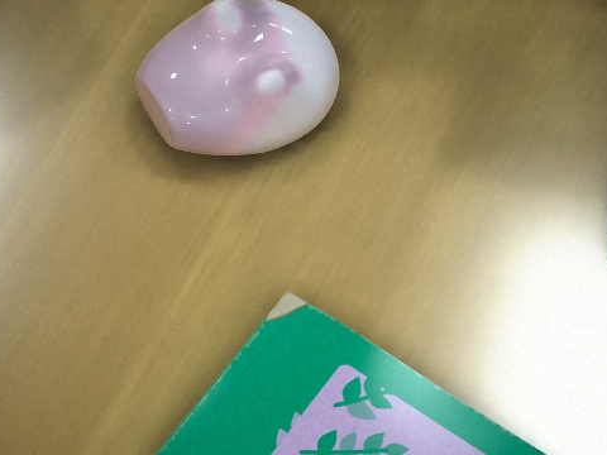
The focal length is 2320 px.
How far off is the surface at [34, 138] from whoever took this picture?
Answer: Its depth is about 93.8 centimeters.
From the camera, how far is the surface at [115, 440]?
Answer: I'd estimate 87.7 centimeters.
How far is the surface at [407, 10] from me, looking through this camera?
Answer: The surface at [407, 10] sits about 97.4 centimeters away.
